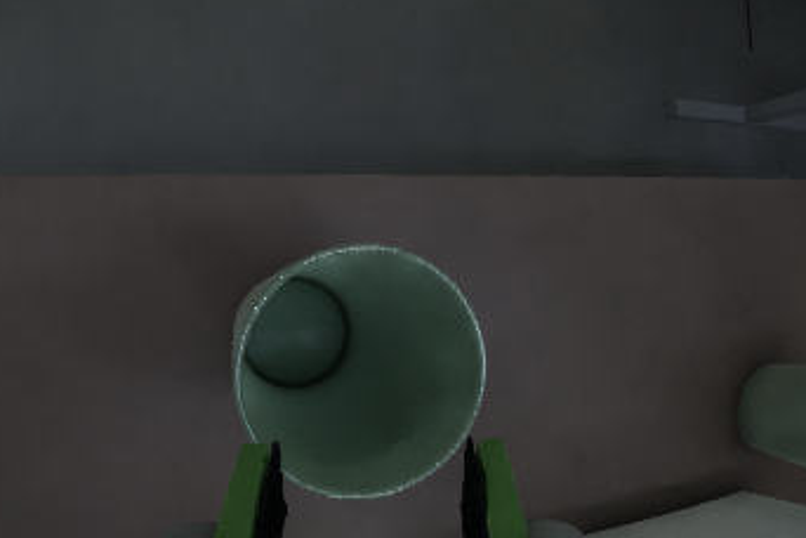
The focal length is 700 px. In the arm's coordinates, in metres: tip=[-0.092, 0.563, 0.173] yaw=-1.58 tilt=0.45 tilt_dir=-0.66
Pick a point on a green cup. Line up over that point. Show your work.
Green cup: pixel (319, 366)
Where the gripper would land: (263, 356)
Offset right in the image ≈ 0.031 m
Offset up in the image ≈ -0.007 m
Image right, in the arm's axes = (cos(yaw), sin(yaw)) = (cos(-1.58), sin(-1.58)) = (-0.009, -1.000)
Image up, in the arm's axes = (-sin(yaw), cos(yaw)) = (1.000, -0.009)
Move = offset right * image right + offset up * image up = 0.031 * (-0.009, -1.000) + (-0.007) * (1.000, -0.009) = (-0.007, -0.031) m
Target = tip + move = (-0.092, 0.563) + (-0.007, -0.031) = (-0.099, 0.532) m
Length of the move = sqrt((-0.007)^2 + (-0.031)^2) = 0.032 m
Already lined up (within 0.02 m)? 0.032 >= 0.02, so no
